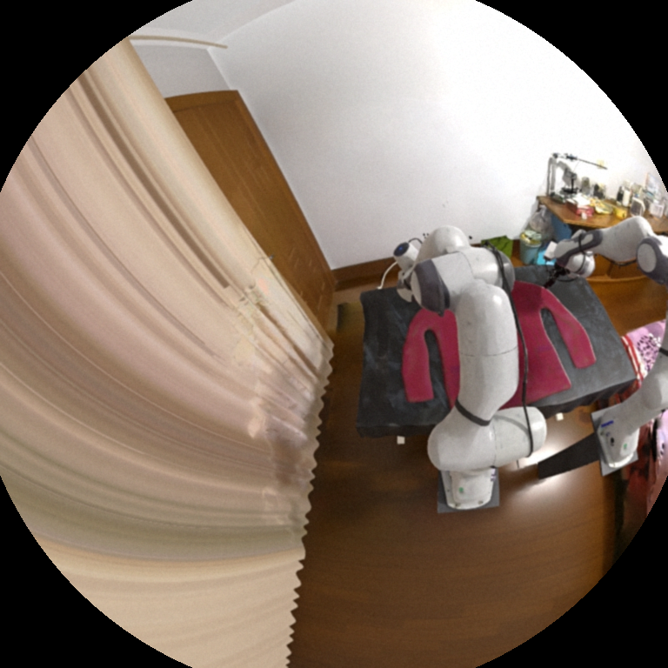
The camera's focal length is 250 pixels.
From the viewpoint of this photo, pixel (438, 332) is 97.7cm away.
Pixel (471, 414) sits 36.4cm from the camera.
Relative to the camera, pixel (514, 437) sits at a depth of 34.2cm.
